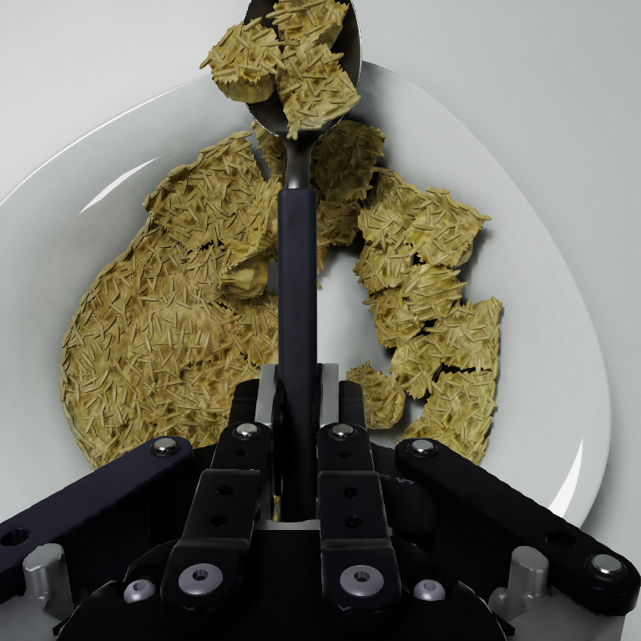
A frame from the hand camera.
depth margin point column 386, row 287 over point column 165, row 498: 4 in
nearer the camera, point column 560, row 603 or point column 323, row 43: point column 560, row 603
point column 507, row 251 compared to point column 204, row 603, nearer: point column 204, row 603
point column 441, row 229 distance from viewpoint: 10 in
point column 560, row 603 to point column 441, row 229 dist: 6 in
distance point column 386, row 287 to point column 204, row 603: 7 in
